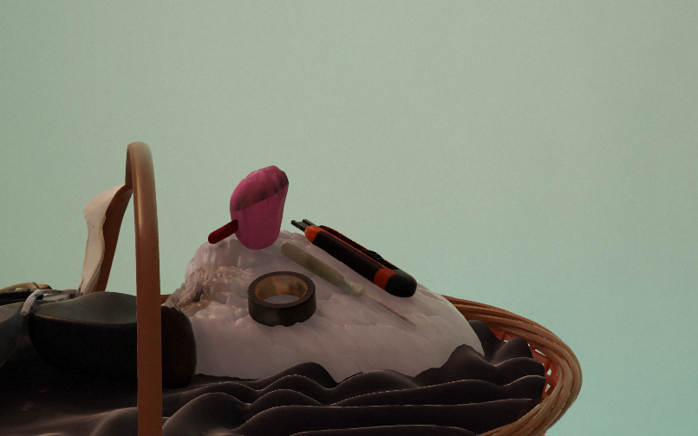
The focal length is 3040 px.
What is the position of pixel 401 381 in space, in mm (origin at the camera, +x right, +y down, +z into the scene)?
(40, 127, 2351)

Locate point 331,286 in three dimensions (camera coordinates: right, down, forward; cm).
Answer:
(-1.4, 5.6, 246.9)

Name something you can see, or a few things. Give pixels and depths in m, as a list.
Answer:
- pink rounded block (251,204): 2.491 m
- black tape roll (300,289): 2.446 m
- screwdriver (299,259): 2.488 m

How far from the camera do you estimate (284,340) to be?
2404mm

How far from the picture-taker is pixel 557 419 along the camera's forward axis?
227.3 cm

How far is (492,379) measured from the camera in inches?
93.82

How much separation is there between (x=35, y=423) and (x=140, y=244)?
9.65 inches

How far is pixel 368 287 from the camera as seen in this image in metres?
2.48

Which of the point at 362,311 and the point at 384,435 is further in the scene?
the point at 362,311

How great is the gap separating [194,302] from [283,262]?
82mm

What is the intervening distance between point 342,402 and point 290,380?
50 mm

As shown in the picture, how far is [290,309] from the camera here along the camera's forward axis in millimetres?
2409

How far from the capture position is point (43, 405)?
233.2 centimetres

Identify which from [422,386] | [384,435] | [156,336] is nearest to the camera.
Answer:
[156,336]

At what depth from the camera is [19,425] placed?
227.7 cm

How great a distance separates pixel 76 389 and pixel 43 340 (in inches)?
2.21

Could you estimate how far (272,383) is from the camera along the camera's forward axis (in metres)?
2.34

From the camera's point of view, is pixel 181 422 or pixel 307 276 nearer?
pixel 181 422
